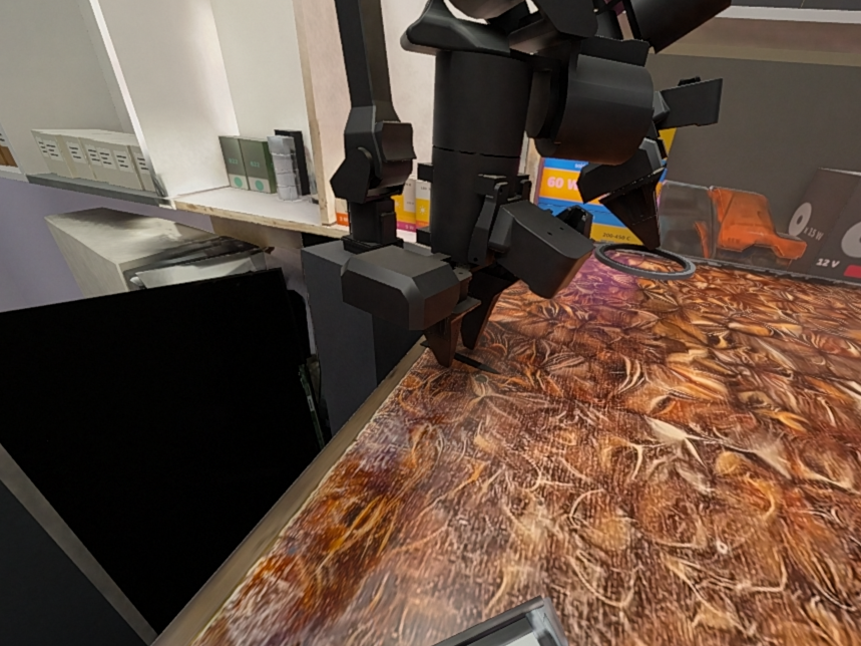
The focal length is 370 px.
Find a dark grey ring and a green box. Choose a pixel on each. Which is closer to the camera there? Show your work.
Dark grey ring: pixel (600, 248), depth ≈ 37.0 cm
Green box: pixel (239, 176), depth ≈ 101.7 cm
Comparison: 37.0 < 101.7
Closer to the camera: dark grey ring
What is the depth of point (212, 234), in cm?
109.8
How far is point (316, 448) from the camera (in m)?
0.98
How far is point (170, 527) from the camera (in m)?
0.81
